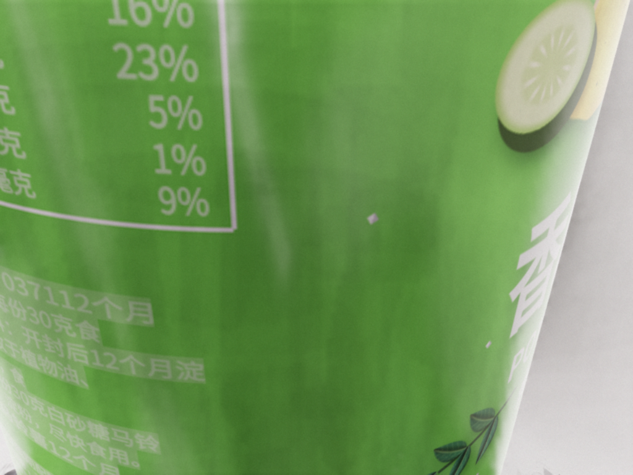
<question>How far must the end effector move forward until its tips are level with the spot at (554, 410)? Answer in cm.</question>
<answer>3.2 cm</answer>
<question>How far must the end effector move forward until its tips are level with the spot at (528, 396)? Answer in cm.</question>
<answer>3.2 cm</answer>
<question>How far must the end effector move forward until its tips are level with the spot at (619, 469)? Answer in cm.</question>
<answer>3.5 cm</answer>
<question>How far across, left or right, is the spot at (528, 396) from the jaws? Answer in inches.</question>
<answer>2.1 in to the right</answer>
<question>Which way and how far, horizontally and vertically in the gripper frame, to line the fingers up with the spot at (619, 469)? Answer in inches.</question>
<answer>3.1 in to the right and 0.8 in down</answer>
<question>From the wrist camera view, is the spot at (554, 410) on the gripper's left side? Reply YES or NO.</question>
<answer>NO</answer>
